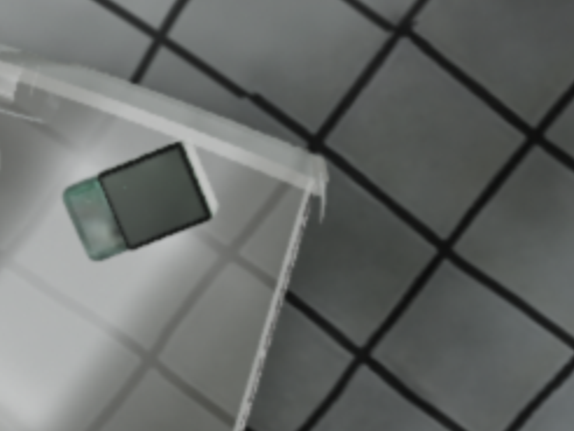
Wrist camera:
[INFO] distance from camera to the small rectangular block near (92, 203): 21 cm
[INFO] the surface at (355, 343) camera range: 25 cm
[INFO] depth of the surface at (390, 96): 24 cm
